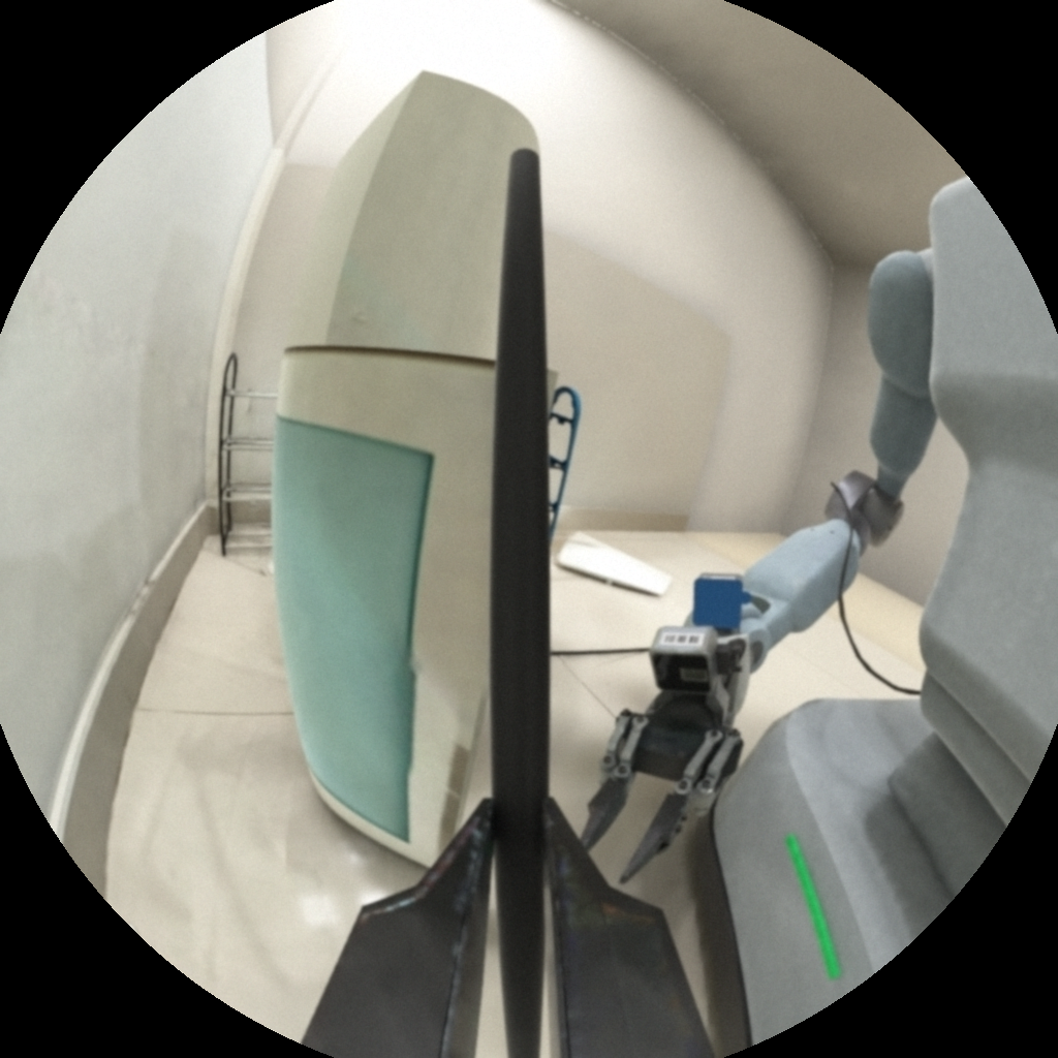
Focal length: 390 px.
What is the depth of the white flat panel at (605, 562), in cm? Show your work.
Physical size ≈ 41.2 cm
Endpoints: (562, 548), (669, 584)
Size in the image = √((669 − 562)² + (584 − 548)²) = 113 px
Distance = focal length × physical size / size in the image = 390 × 41.2 / 113 = 142.2 cm
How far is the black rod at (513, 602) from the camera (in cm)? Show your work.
Physical size ≈ 1.0 cm
Endpoints: (488, 602), (550, 602)
Size in the image = 550 − 488 = 62 px
Distance = focal length × physical size / size in the image = 390 × 1.0 / 62 = 6.3 cm
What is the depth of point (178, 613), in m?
0.57
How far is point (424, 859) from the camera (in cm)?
31.4
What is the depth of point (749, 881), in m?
0.23
